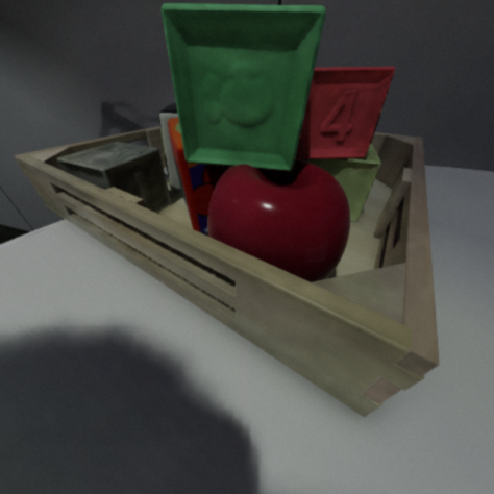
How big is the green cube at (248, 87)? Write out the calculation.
Real size ≈ 5.3 cm
Opposite edges: (173, 86), (310, 88)
Apparent size = sqrt((310 - 173)^2 + (88 - 86)^2) = 137 px
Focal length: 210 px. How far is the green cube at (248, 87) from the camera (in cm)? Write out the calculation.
Depth = focal length * real size / apparent size = 210 * 5.3 / 137 = 8.1 cm
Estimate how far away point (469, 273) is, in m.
0.14
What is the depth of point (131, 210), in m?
0.11
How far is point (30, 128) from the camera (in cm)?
86.0
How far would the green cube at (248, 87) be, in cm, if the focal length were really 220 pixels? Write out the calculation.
Depth = focal length * real size / apparent size = 220 * 5.3 / 137 = 8.5 cm
